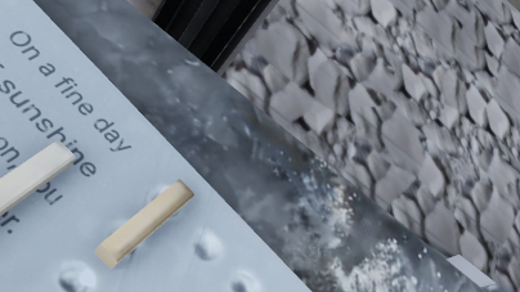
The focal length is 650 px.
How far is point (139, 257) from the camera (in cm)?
25.4
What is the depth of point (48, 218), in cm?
23.9
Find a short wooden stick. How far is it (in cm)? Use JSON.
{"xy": [148, 216], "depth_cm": 25.2}
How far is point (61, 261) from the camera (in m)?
0.236
